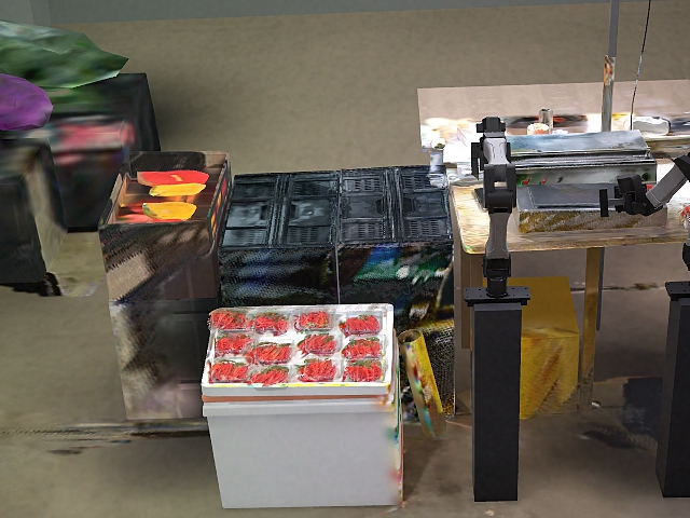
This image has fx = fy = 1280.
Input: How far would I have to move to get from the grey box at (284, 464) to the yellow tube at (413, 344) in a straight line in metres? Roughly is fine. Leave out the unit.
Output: 0.6
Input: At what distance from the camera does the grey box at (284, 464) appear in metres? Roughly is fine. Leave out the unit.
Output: 4.1
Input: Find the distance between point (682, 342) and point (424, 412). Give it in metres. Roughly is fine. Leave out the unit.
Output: 1.0
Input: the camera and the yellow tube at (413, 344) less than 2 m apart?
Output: No
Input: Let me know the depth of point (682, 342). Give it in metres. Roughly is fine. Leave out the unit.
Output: 3.9
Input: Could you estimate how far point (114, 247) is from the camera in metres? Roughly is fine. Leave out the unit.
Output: 4.3
